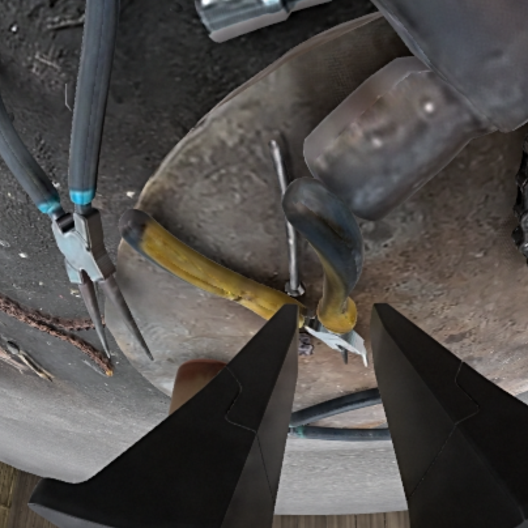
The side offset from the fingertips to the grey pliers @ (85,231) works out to 3.6 inches to the left.
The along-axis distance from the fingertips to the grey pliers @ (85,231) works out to 1.2 inches.
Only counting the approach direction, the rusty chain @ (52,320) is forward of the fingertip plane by 5.5 inches.
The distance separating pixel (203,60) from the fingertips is 4.1 inches.
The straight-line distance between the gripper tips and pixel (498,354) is 5.6 inches.
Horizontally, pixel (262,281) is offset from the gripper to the left.
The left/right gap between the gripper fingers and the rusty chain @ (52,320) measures 10.2 inches to the left.
